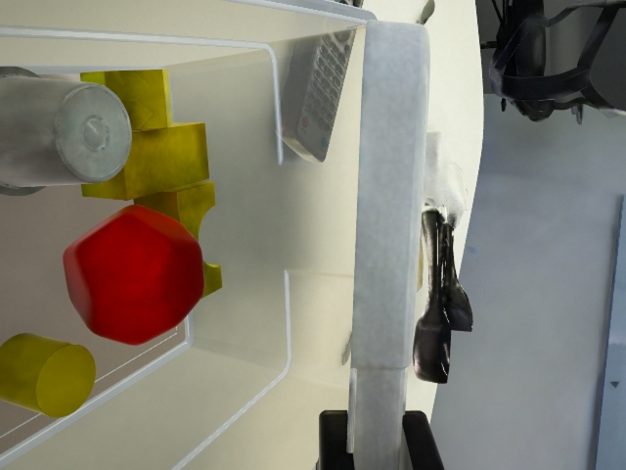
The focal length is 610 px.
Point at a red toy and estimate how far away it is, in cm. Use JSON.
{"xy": [134, 288], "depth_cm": 24.4}
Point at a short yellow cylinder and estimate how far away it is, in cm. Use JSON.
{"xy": [45, 388], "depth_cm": 23.5}
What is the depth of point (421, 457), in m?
0.13
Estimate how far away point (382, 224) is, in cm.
12.2
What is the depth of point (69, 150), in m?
0.22
